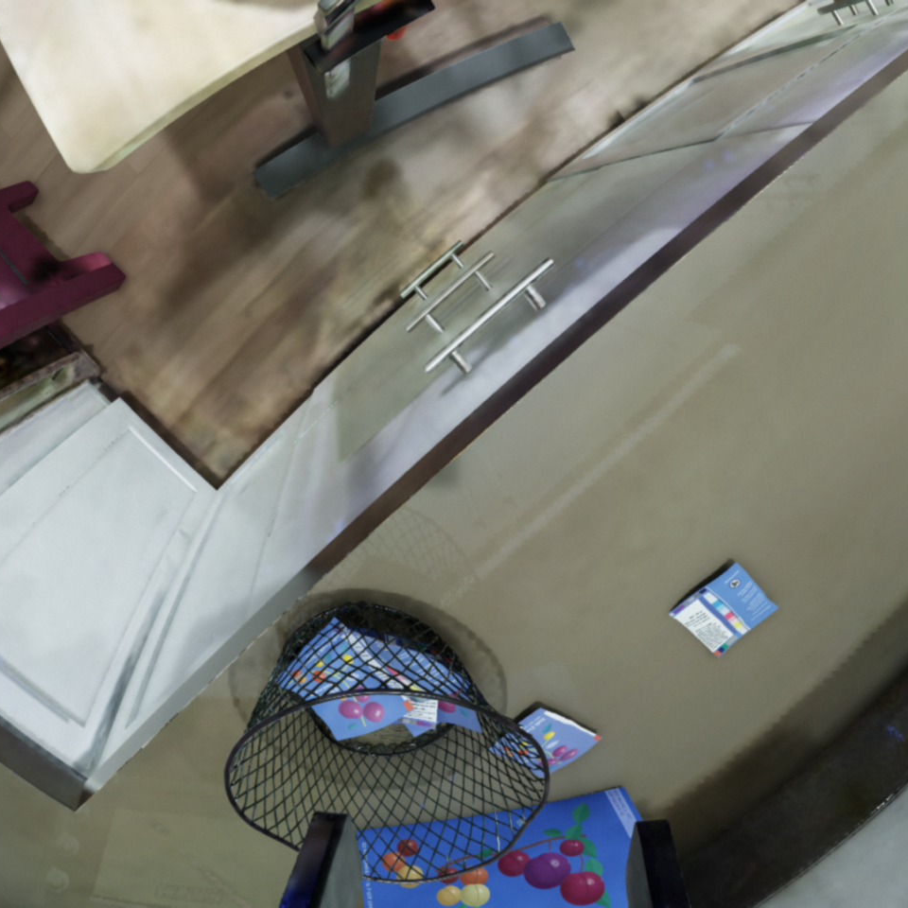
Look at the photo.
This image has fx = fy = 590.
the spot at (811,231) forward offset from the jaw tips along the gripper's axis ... 29 cm
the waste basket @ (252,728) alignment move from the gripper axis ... 12 cm to the left, 9 cm down
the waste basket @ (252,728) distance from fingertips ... 20 cm
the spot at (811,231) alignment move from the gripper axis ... 20 cm to the right, 16 cm up
